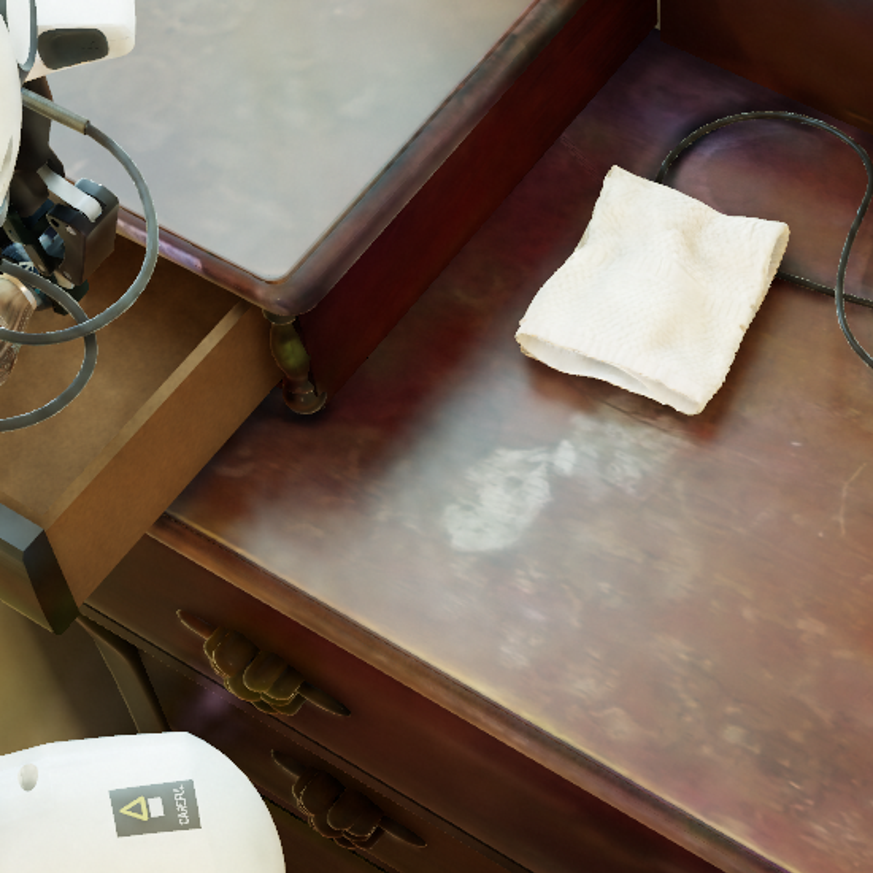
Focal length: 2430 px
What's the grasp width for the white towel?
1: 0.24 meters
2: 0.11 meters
2
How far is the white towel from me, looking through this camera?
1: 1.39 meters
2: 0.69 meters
1
